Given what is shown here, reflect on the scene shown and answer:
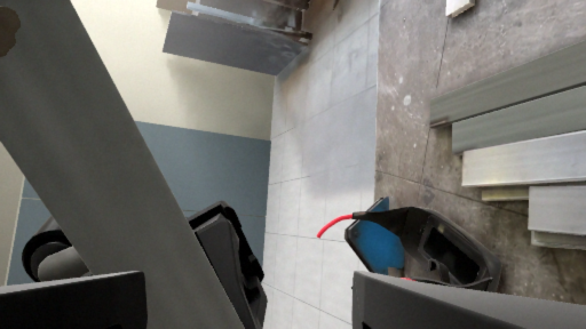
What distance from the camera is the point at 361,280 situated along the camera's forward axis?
0.09 meters

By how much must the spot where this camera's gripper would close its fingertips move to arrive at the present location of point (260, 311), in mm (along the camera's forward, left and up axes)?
(139, 8, -53)

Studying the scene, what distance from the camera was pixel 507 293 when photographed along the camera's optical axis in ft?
1.36

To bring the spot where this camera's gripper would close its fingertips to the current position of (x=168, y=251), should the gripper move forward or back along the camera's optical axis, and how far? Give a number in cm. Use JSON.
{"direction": "forward", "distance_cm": 6.2}

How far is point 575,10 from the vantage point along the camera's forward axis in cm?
38.4

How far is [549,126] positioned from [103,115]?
1.261 feet

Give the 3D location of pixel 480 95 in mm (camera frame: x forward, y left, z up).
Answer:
(465, -208, 77)

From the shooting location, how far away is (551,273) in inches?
14.79

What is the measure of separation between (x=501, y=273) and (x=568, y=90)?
0.19 m

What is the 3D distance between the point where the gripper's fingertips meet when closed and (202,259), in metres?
0.07

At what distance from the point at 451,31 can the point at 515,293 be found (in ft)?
1.06

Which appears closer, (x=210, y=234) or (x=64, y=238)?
(x=210, y=234)

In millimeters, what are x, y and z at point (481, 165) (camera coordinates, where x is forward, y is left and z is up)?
(426, -191, -1)

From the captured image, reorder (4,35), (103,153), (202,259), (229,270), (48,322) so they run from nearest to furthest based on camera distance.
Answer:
(48,322) < (4,35) < (103,153) < (202,259) < (229,270)

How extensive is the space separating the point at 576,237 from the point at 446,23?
32.1 cm

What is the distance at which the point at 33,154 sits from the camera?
13.7cm

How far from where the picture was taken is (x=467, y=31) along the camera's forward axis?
0.51 m

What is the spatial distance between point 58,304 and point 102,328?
17mm

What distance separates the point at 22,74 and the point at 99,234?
0.195 feet

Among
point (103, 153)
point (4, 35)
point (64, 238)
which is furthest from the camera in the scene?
point (64, 238)

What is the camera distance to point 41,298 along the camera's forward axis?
6.2cm

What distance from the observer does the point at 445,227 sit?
484mm

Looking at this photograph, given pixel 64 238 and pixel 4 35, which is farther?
pixel 64 238

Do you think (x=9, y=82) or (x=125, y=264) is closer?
(x=9, y=82)

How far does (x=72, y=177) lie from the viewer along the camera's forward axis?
0.14 m

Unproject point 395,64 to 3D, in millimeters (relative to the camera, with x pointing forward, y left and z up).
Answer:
(646, -158, 154)

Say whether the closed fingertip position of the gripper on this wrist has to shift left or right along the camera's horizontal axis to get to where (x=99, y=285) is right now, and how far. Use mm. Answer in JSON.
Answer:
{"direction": "left", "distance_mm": 26}
